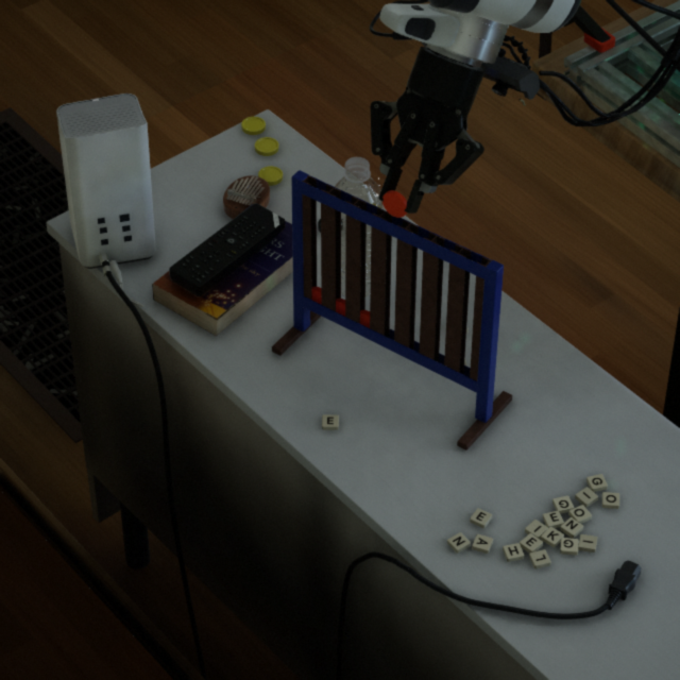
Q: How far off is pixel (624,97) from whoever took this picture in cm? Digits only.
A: 272
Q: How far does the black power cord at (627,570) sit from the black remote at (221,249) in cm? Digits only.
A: 65
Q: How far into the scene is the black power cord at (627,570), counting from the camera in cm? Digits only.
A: 235
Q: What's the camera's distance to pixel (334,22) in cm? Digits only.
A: 414
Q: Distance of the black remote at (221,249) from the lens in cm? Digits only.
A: 266
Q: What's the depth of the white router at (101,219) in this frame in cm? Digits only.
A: 265
